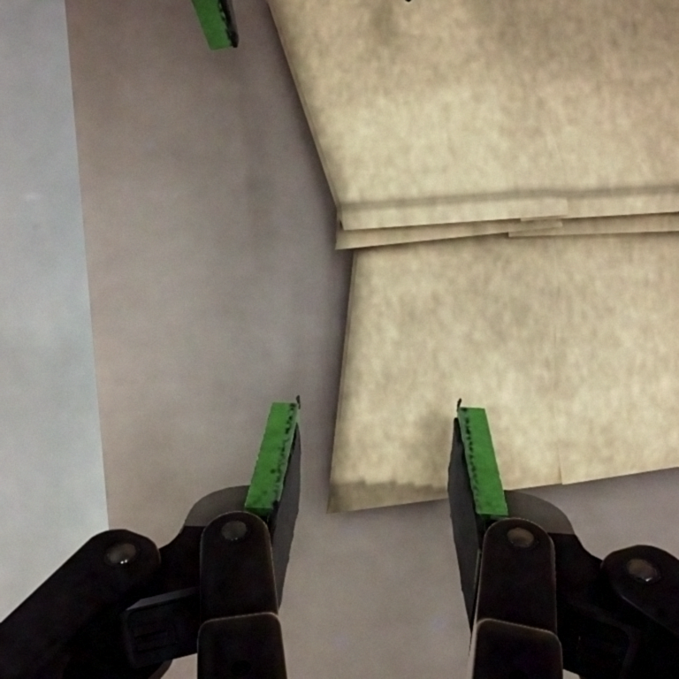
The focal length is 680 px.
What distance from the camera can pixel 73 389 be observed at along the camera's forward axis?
1.09 metres

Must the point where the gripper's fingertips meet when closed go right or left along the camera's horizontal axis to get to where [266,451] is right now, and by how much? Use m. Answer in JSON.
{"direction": "left", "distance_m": 0.024}

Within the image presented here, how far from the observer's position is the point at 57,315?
1089 mm

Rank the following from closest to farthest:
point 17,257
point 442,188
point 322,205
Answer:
point 442,188 → point 322,205 → point 17,257

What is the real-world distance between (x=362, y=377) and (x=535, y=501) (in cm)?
6.9

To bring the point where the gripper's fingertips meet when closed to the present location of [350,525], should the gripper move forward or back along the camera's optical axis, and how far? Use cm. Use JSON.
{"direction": "forward", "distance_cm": 5.1}

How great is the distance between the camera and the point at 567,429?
0.19 meters

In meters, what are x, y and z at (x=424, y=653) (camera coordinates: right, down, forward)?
(0.027, 0.099, 0.216)

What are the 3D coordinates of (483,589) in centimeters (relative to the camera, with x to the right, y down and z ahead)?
(2.3, 4.0, 10.8)

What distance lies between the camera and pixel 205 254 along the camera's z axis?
213 millimetres

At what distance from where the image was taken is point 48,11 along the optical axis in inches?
41.97

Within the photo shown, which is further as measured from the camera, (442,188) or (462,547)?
(442,188)

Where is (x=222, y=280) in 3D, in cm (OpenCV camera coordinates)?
(-3.6, -1.8, 21.3)

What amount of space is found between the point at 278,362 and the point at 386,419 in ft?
0.14

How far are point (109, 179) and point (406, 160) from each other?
0.313 feet

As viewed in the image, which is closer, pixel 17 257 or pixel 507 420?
pixel 507 420

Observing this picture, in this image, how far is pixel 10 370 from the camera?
1.10m

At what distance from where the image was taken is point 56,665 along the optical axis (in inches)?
3.88

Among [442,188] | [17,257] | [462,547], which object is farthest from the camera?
[17,257]

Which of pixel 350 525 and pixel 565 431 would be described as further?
pixel 350 525

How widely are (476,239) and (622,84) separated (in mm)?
56

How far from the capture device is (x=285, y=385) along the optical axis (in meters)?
0.21

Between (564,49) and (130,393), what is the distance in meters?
0.16

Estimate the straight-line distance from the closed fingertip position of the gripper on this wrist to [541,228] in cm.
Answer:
7.1

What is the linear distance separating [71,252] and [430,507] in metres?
1.00

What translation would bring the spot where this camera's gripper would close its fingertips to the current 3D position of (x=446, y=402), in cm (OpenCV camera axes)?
(2.1, -0.7, 2.8)

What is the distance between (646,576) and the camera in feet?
0.36
